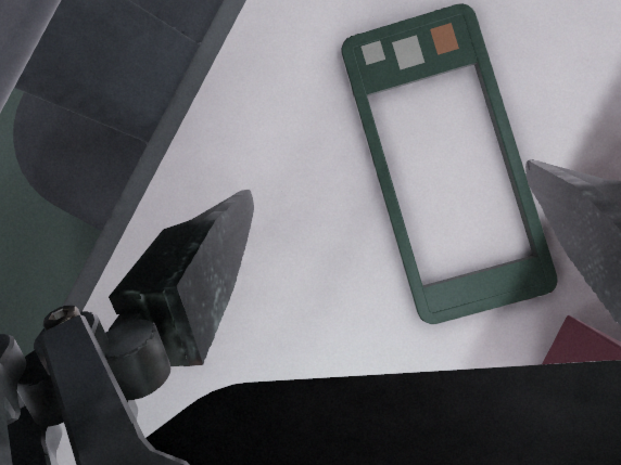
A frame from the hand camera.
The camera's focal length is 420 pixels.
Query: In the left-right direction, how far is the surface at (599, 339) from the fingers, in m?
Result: 0.106 m to the right
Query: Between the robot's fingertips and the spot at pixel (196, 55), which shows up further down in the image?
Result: The robot's fingertips
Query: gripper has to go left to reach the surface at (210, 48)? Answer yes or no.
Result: Yes
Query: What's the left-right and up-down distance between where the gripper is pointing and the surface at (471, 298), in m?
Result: 0.055 m to the right / 0.094 m down
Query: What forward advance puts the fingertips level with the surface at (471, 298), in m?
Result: 0.055 m
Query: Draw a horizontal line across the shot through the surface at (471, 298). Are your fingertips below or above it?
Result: Above
